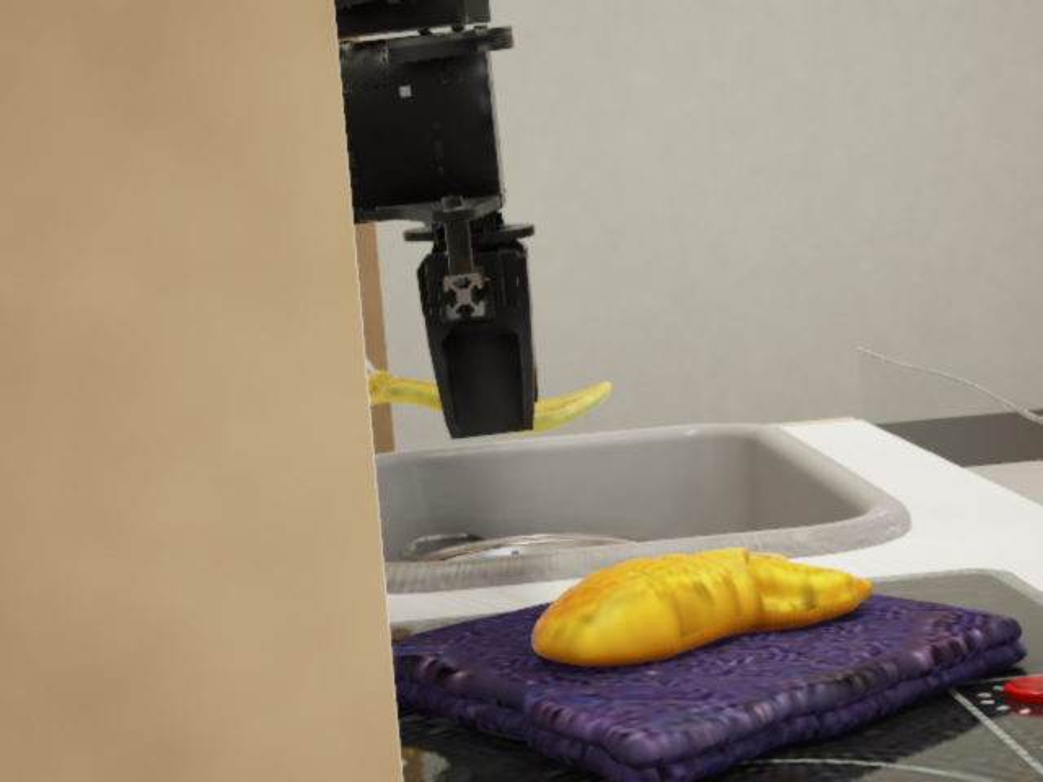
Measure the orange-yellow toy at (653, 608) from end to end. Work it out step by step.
Physical span ≈ 7.0 cm
Edge pixels: (534, 628), (852, 575)
Span in pixels = √((852 - 534)² + (628 - 575)²) = 322 px
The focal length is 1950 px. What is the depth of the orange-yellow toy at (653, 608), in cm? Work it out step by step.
Distance = focal length · physical span / span in pixels = 1950 · 7.0 / 322 = 42.4 cm
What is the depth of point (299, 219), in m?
0.195
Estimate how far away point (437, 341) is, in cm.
52.4
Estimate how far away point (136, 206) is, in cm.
19.4
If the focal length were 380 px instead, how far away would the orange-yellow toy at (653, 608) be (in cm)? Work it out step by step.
Distance = focal length · physical span / span in pixels = 380 · 7.0 / 322 = 8.3 cm
